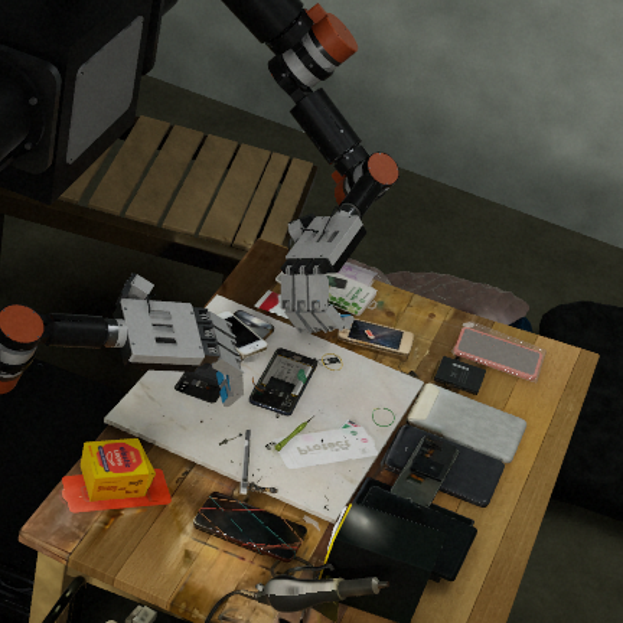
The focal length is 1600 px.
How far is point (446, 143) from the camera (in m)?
4.768
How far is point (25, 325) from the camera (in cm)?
222.9
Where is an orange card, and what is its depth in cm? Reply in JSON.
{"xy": [78, 488], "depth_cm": 242.8}
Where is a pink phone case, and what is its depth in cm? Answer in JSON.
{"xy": [491, 354], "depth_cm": 293.2}
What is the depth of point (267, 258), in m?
3.012
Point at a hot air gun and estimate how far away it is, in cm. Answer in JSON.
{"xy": [293, 594], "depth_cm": 227.7}
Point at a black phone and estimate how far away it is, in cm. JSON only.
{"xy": [222, 512], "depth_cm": 244.4}
